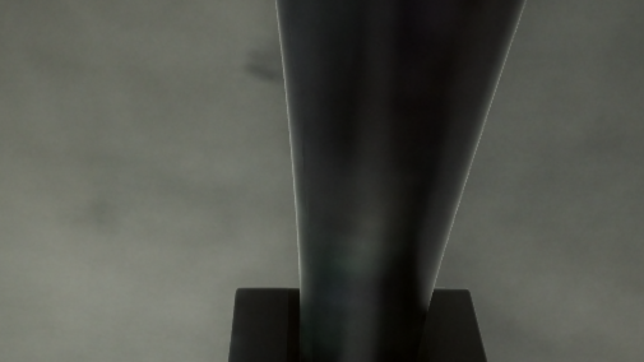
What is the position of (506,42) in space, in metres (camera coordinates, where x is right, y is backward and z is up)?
(0.011, -0.061, 0.008)

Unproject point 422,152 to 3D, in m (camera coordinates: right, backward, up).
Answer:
(0.006, -0.066, 0.002)

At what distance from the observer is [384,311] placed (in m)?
0.083

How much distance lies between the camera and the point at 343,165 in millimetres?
67

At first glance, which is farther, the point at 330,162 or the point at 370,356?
the point at 370,356

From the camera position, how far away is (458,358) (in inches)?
3.72

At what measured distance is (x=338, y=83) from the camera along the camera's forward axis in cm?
6.1

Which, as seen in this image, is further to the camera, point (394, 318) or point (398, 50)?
point (394, 318)

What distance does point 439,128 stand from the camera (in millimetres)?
65

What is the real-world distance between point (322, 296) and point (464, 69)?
2.8cm

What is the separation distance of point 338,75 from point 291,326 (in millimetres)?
44

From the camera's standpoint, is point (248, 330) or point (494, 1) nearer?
point (494, 1)

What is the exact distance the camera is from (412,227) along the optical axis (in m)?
0.073

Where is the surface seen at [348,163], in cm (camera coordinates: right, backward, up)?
(0.2, -6.7, 0.1)

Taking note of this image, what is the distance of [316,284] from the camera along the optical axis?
0.081 m

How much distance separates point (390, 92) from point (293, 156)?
11mm

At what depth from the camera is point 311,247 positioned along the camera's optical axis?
77 mm

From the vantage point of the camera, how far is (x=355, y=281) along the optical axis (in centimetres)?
7.9
